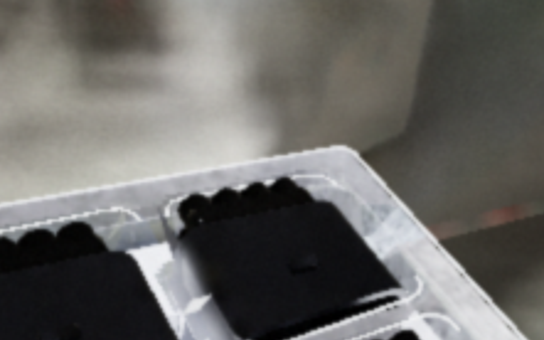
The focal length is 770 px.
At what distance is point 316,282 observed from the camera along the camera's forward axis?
197mm

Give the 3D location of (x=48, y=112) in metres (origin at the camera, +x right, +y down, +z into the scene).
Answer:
(-0.066, -0.017, 0.248)

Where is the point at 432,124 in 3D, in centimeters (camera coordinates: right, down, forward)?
(6.9, -2.0, 32.7)

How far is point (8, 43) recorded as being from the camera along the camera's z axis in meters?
0.23

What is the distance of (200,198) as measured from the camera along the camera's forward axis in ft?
0.73

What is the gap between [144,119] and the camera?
0.26 meters

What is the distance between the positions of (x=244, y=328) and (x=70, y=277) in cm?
4.2

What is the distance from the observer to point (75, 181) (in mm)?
267

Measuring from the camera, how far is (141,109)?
0.26m

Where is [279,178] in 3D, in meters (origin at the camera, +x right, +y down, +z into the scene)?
(0.003, 0.003, 0.234)

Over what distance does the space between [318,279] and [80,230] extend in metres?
0.06

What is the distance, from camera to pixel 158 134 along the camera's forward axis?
270 millimetres

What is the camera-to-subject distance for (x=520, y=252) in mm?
357

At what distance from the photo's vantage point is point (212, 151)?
0.28 meters
